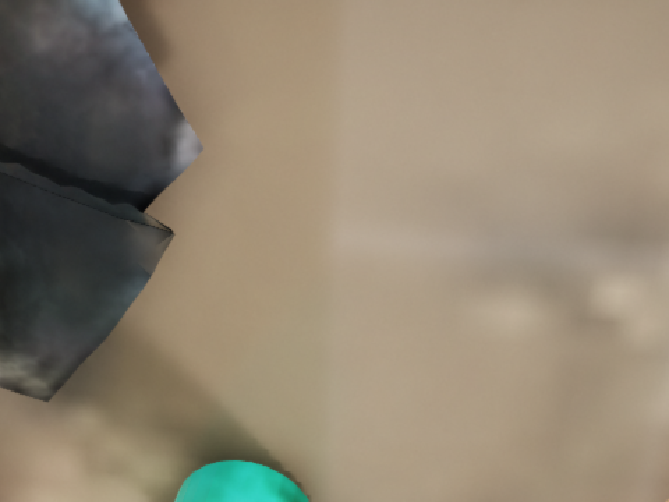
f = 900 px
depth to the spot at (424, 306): 23 centimeters.
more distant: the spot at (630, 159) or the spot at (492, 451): The spot at (492, 451).
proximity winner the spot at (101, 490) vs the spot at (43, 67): The spot at (43, 67).
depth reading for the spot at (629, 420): 24 centimeters.
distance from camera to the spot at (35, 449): 27 centimeters.
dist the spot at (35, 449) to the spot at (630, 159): 19 centimeters.
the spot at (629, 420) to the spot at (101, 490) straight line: 16 centimeters.
